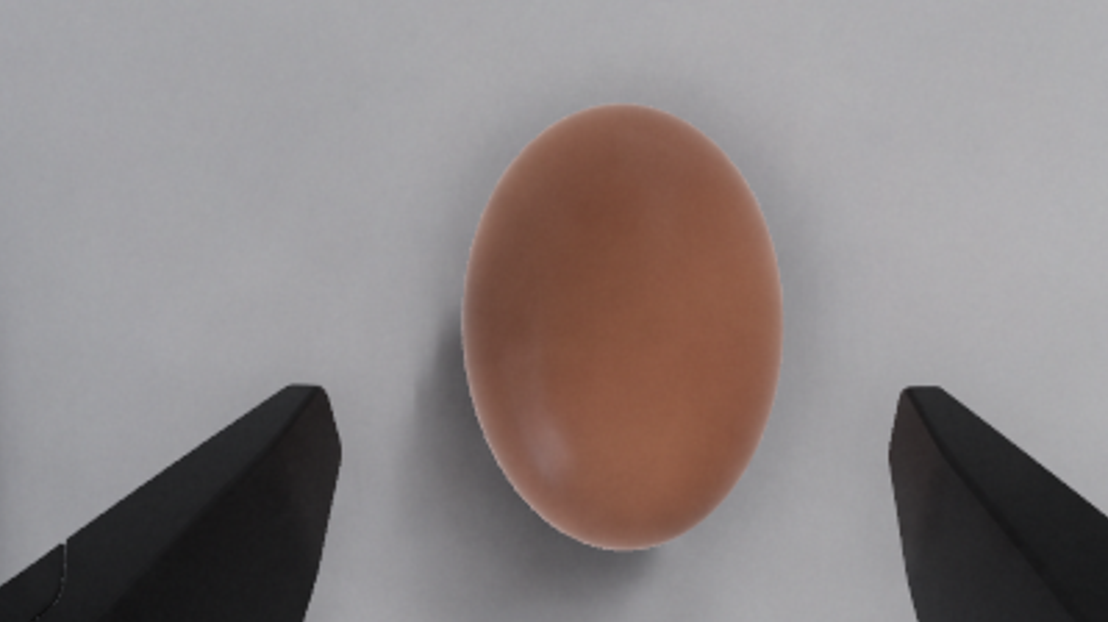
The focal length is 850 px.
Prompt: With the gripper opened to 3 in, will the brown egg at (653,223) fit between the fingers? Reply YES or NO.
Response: YES

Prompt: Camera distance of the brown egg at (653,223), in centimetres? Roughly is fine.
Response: around 9 cm

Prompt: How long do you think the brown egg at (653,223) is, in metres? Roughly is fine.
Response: around 0.05 m

